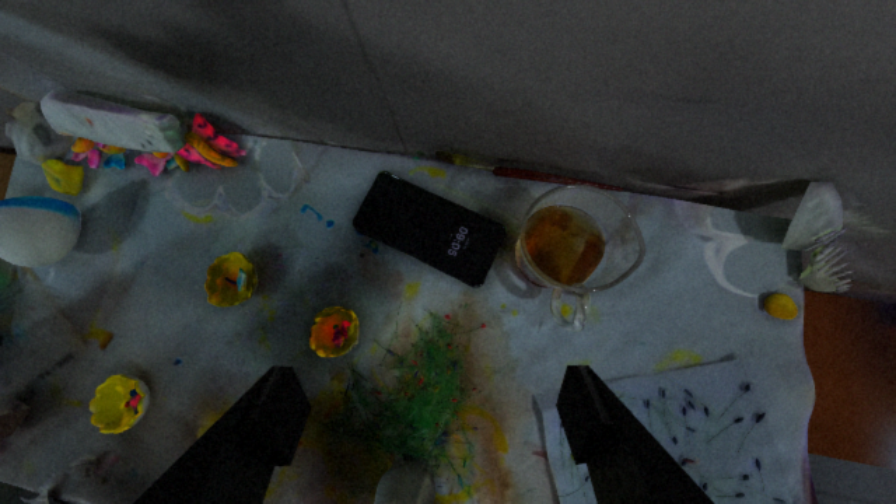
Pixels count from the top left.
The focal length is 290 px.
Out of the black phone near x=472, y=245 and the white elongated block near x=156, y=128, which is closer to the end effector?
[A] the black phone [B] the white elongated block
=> [A] the black phone
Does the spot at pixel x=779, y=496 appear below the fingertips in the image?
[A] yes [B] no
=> [A] yes
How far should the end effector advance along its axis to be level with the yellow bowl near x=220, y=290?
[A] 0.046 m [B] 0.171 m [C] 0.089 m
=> [B] 0.171 m
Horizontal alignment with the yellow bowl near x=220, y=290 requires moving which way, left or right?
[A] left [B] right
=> [A] left
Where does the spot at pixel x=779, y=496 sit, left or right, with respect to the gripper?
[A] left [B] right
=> [B] right
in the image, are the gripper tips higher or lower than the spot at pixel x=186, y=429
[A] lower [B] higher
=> [B] higher
